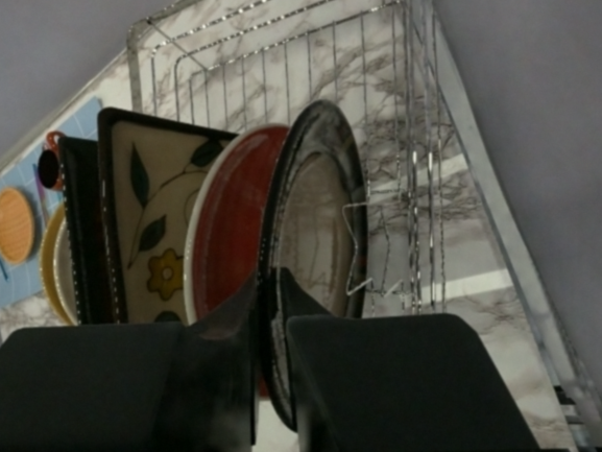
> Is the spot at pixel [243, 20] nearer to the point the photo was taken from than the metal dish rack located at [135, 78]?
no
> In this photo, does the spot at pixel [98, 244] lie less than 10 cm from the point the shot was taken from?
no
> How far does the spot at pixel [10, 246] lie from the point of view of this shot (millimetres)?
Depth: 577 mm.
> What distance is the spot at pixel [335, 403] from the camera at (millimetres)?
26 mm, roughly.
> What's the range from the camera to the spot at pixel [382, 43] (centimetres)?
Looks like 30.6 cm.
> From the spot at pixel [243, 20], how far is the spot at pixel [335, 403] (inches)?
~18.0 in
